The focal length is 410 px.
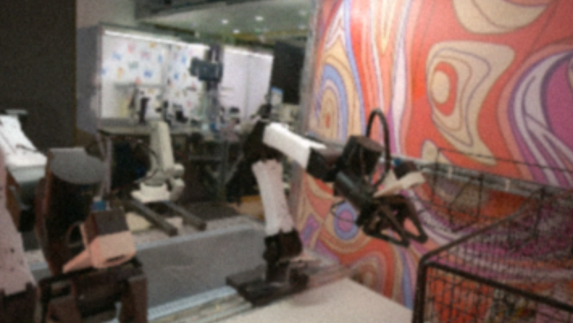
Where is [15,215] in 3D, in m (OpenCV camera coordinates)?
(-0.320, 0.064, 0.456)

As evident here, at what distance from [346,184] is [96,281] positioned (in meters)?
0.549

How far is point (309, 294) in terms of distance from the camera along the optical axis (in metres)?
1.090

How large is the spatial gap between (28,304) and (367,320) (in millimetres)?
733

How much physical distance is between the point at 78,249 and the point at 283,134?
0.637 m

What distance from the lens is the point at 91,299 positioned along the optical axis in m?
0.388

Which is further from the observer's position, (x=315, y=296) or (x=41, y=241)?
(x=315, y=296)

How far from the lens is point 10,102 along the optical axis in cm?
188.5

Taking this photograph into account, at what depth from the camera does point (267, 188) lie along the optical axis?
1.055 meters

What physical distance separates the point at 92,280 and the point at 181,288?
2.298ft

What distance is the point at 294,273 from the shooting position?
1109 mm

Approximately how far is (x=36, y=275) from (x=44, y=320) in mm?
781

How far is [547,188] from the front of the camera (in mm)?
886

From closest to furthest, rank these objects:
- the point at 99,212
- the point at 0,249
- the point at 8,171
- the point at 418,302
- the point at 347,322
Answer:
the point at 418,302
the point at 99,212
the point at 8,171
the point at 0,249
the point at 347,322

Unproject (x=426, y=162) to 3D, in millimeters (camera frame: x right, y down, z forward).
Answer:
(353, 3, 1071)

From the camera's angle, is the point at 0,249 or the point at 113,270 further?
the point at 0,249

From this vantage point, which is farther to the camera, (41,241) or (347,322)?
(347,322)

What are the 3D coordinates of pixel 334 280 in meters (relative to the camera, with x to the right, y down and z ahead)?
(0.139, 0.348, 1.204)

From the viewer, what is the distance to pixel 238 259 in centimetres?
126.6

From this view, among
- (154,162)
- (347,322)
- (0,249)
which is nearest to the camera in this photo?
(0,249)

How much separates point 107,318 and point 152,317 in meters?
0.516

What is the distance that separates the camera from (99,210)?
0.353m

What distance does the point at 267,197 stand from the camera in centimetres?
105.5
